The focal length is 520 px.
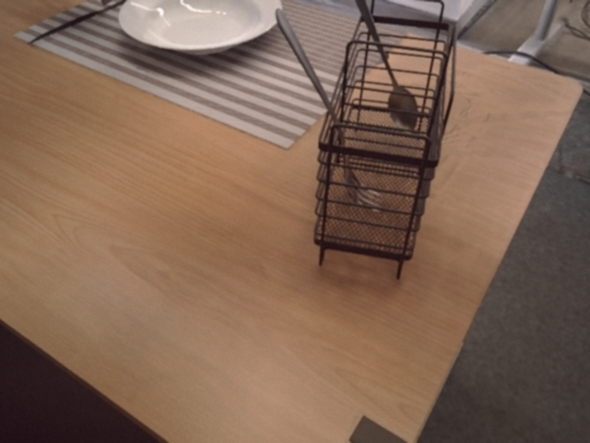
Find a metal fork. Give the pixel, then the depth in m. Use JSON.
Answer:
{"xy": [314, 79], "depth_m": 0.348}

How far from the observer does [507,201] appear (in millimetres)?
492

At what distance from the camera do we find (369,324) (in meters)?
0.40

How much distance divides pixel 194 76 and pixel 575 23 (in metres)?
2.00

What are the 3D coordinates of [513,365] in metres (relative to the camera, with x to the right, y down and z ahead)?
(0.438, 0.290, 1.055)

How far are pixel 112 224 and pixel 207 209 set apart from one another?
0.280ft

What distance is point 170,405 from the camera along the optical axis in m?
0.35

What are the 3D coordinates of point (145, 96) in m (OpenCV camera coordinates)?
(-0.175, -0.146, 0.612)

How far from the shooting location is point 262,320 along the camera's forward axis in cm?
40.1

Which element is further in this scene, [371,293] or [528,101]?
[528,101]

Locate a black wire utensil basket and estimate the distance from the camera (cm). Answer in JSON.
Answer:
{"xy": [426, 166], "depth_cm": 33.9}

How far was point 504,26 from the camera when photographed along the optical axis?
2.06m

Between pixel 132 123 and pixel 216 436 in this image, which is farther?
pixel 132 123

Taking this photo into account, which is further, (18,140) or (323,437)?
(18,140)

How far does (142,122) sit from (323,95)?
0.952ft

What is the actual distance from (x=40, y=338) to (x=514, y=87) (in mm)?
568

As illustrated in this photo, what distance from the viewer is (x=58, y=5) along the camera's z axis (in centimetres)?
77.9

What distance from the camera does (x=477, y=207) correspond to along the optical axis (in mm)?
487

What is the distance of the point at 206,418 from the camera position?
348 mm
